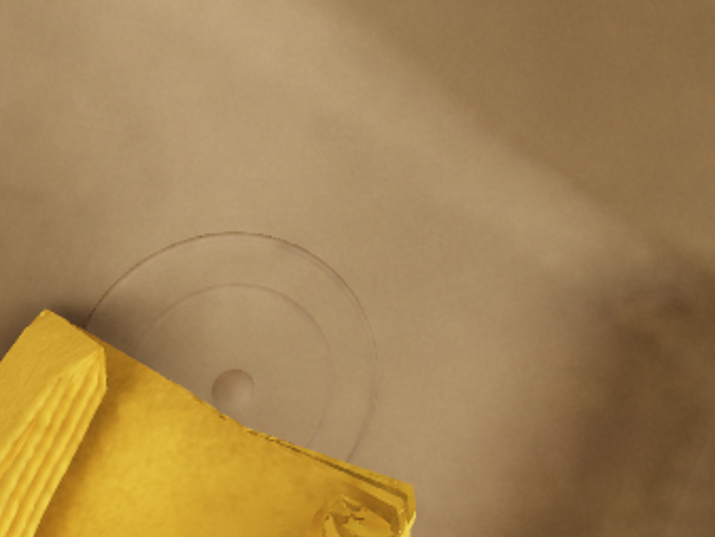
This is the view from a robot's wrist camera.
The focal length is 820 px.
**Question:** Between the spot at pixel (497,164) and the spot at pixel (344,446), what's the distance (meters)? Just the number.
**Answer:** 0.063

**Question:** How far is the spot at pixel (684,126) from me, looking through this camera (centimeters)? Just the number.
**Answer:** 12.6

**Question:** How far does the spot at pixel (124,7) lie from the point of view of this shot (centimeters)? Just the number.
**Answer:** 13.7

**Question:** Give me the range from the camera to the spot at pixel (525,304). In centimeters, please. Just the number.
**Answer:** 17.4

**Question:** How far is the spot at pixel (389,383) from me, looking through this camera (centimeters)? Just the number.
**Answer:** 16.4

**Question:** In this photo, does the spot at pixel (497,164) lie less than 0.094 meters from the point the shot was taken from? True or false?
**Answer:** false

